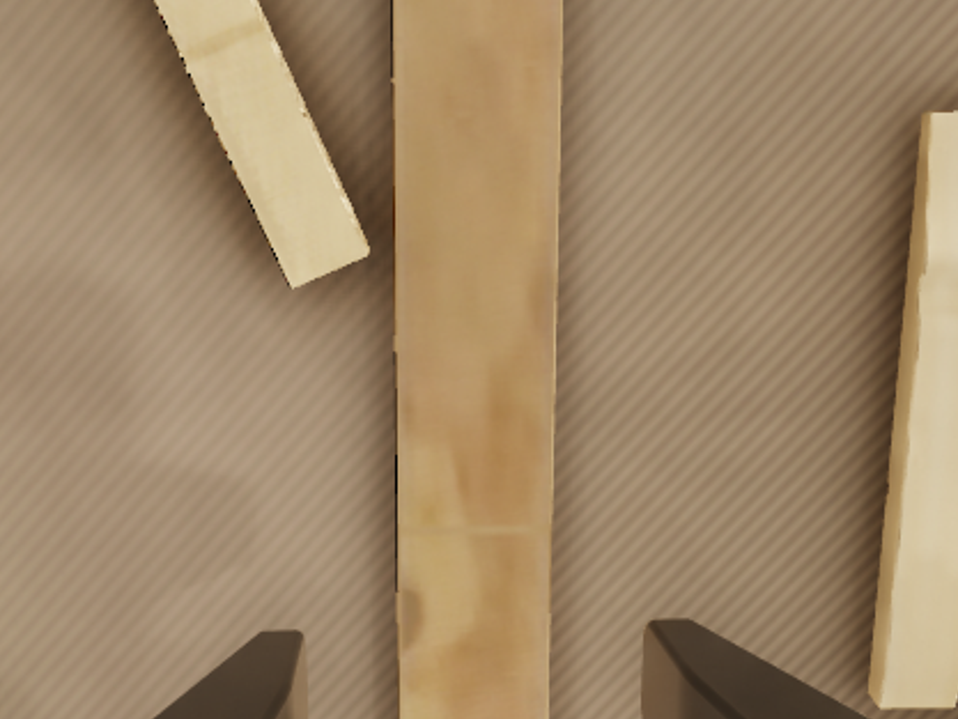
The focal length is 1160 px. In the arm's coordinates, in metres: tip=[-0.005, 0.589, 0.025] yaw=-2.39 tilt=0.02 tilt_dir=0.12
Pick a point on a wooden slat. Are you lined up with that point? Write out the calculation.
Wooden slat: pixel (483, 561)
Going straight down, the gripper lands at: (458, 532)
Gap right in the image ≈ 0.002 m
Gap up in the image ≈ -0.003 m
Image right, in the arm's axes = (cos(yaw), sin(yaw)) = (cos(-2.39), sin(-2.39)) = (-0.731, -0.683)
Image up, in the arm's axes = (-sin(yaw), cos(yaw)) = (0.683, -0.731)
Move = gap right × image right + gap up × image up = 0.002 × (-0.731, -0.683) + (-0.003) × (0.683, -0.731) = (-0.004, 0.001) m
Target = tip + move = (-0.005, 0.589) + (-0.004, 0.001) = (-0.009, 0.590) m
Length of the move = √((-0.004)² + 0.001²) = 0.004 m
Lined up (within 0.02 m)? 0.004 < 0.02, so yes
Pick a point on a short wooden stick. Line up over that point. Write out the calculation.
Short wooden stick: pixel (943, 263)
Going straight down, the gripper lands at: (458, 532)
Gap right in the image ≈ 0.055 m
Gap up in the image ≈ 0.033 m
Image right, in the arm's axes = (cos(yaw), sin(yaw)) = (cos(-2.39), sin(-2.39)) = (-0.731, -0.683)
Image up, in the arm's axes = (-sin(yaw), cos(yaw)) = (0.683, -0.731)
Move = gap right × image right + gap up × image up = 0.055 × (-0.731, -0.683) + 0.033 × (0.683, -0.731) = (-0.018, -0.062) m
Target = tip + move = (-0.005, 0.589) + (-0.018, -0.062) = (-0.023, 0.527) m
Length of the move = √((-0.018)² + (-0.062)²) = 0.065 m
Lined up already (within 0.02 m)? 0.065 ≥ 0.02, so no
